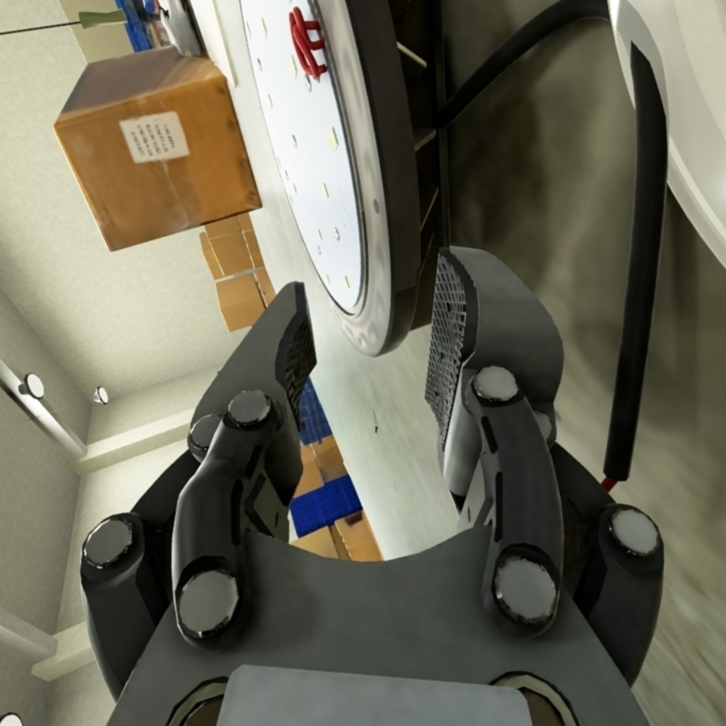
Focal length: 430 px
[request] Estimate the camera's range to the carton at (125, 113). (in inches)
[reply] around 31.7 inches
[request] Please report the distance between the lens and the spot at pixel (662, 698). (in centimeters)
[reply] around 15.2 centimeters
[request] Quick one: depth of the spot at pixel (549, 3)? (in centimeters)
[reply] around 9.4 centimeters
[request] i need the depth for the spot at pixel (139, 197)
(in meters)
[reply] around 0.893 meters
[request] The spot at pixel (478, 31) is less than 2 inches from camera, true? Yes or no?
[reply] no
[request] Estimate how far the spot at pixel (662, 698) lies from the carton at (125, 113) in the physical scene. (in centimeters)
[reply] around 103.3 centimeters
